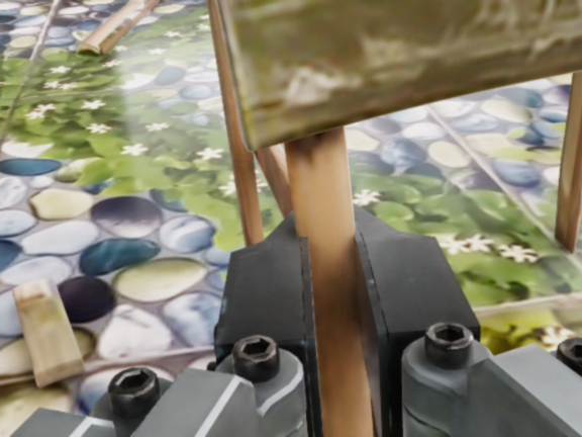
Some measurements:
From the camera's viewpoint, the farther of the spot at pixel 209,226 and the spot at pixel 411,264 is the spot at pixel 209,226.
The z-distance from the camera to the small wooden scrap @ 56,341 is 34.6 cm.
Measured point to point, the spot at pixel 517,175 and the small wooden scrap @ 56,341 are 37.6 cm apart.
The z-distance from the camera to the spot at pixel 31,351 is 34.0 cm.
